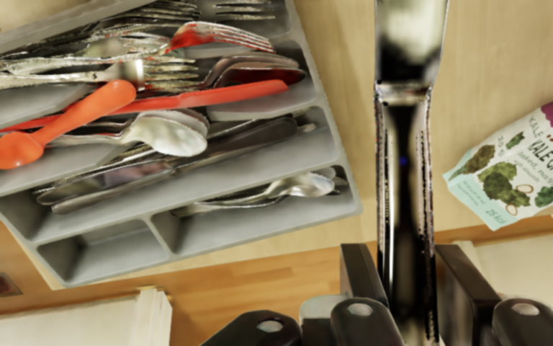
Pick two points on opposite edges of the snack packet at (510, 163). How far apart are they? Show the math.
True span ≈ 8.7 cm
Edges: (493, 133), (537, 212)
Span in pixels = √((537 − 493)² + (212 − 133)²) = 90 px
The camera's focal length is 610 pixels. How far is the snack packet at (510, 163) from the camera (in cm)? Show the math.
Depth = focal length × true span / span in pixels = 610 × 8.7 / 90 = 59.0 cm
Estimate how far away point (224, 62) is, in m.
0.483
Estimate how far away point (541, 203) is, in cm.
55.7
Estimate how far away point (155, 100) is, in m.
0.474
